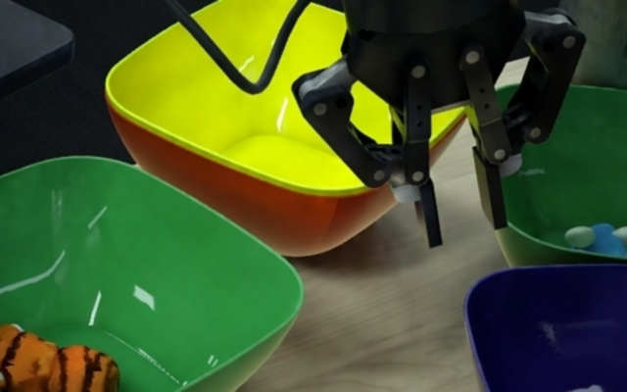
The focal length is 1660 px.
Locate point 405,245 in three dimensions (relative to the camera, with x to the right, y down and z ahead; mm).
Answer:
(58, 31, 1053)

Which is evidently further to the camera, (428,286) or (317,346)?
(428,286)

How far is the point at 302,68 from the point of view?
3.684 feet

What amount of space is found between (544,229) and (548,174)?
0.04 m

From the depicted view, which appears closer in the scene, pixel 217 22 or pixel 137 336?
pixel 137 336

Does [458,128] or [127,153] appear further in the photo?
[127,153]

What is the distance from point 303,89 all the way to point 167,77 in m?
0.33

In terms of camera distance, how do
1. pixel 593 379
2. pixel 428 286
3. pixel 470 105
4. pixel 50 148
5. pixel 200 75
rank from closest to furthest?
pixel 470 105
pixel 593 379
pixel 428 286
pixel 200 75
pixel 50 148

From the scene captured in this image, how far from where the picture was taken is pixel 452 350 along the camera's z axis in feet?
3.18

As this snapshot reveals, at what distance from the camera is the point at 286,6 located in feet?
3.67

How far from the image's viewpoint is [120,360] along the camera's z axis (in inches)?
36.18

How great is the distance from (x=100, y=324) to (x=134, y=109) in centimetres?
16.1

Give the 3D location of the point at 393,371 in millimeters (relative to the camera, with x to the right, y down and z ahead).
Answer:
(46, 100, 945)

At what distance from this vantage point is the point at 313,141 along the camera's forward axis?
1.11m

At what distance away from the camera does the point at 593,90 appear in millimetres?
1080

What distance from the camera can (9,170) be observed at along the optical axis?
2.67m

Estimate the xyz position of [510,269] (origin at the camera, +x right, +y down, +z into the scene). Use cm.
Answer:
(10.7, 4.0, 89.5)

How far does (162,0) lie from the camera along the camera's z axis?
25.63 inches

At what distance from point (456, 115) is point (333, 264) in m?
0.12

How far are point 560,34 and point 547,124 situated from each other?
1.82 inches

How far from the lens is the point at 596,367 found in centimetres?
91.9

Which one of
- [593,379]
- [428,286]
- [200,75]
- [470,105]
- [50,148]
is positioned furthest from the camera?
[50,148]

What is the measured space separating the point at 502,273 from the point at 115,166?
0.748 ft
